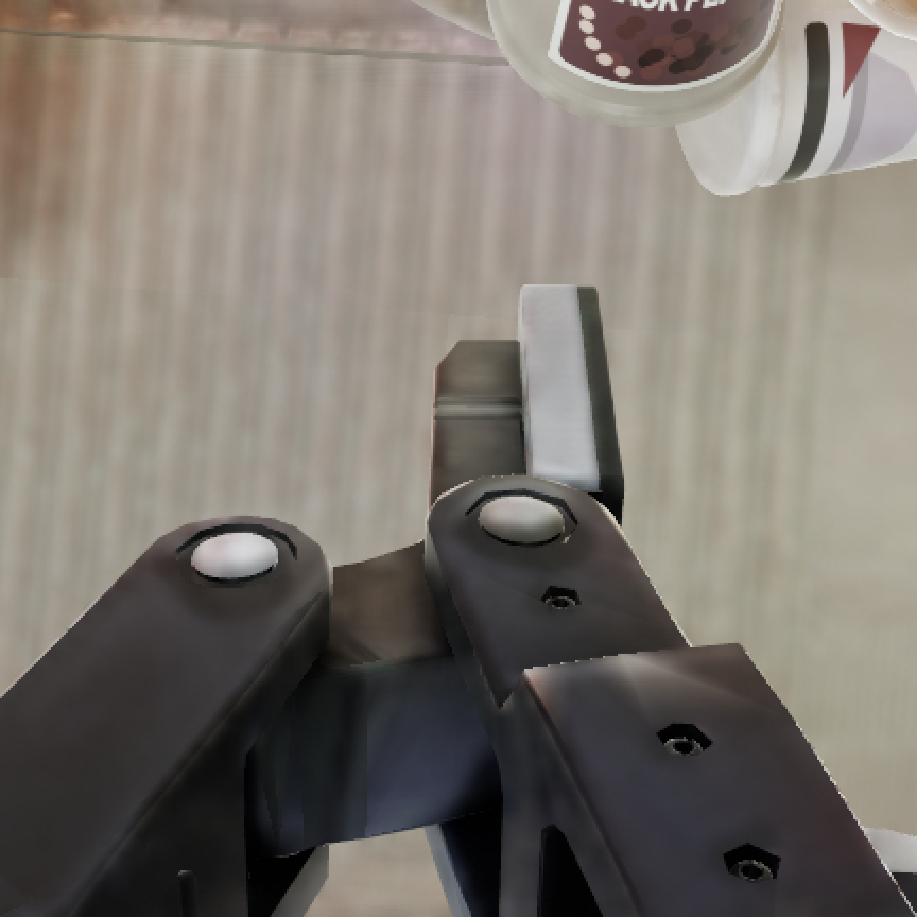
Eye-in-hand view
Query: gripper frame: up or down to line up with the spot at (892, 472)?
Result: down
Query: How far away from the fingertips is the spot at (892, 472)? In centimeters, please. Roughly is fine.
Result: approx. 25 centimeters
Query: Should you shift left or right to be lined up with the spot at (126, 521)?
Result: left
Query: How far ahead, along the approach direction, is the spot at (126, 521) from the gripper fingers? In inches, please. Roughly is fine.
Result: approx. 8 inches
